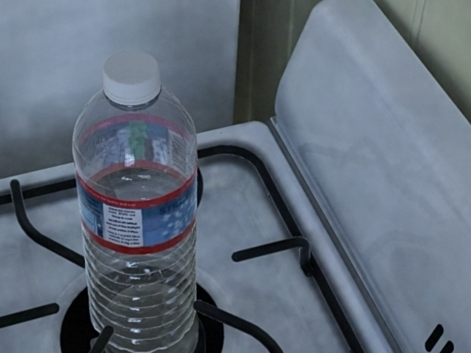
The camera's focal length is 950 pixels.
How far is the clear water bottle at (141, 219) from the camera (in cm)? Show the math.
Physical span ≈ 6.1 cm
Opposite edges: (81, 223), (196, 217)
Apparent span = √((196 - 81)² + (223 - 217)²) = 115 px
Depth = focal length · physical span / apparent span = 950 · 6.1 / 115 = 50.4 cm
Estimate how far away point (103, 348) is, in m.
0.526
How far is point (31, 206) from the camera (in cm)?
65.0
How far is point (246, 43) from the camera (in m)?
0.934
